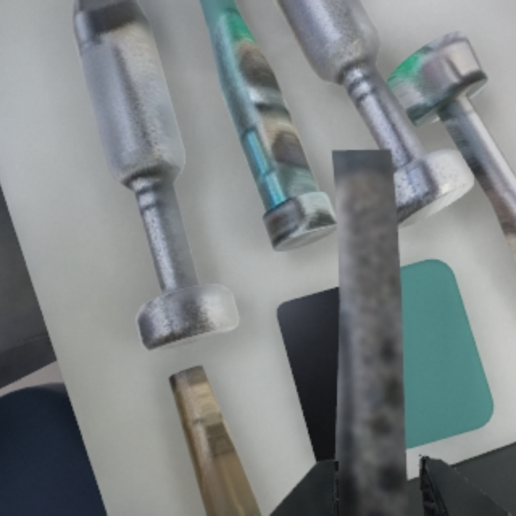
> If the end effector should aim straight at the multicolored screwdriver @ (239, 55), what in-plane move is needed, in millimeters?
30 mm left; 50 mm up
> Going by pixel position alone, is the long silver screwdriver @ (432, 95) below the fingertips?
no
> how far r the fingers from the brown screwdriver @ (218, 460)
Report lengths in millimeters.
65 mm
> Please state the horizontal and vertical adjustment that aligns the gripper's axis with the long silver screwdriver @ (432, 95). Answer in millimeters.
18 mm right; 42 mm up
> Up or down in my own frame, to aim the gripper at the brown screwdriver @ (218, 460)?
down
